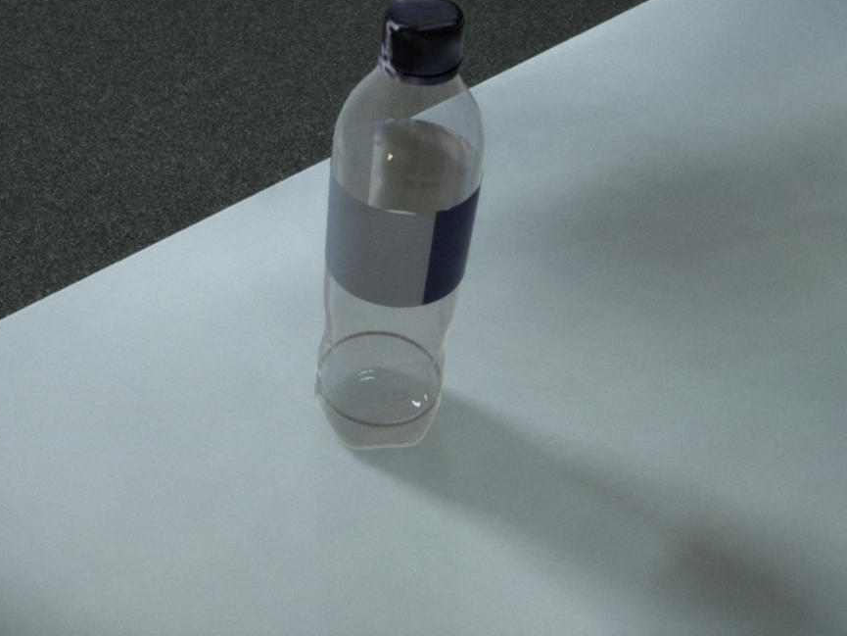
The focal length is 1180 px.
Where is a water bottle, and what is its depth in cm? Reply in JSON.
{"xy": [408, 237], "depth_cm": 46.2}
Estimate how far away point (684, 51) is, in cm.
83.6
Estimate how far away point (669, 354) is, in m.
0.621
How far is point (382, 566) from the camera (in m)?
0.518
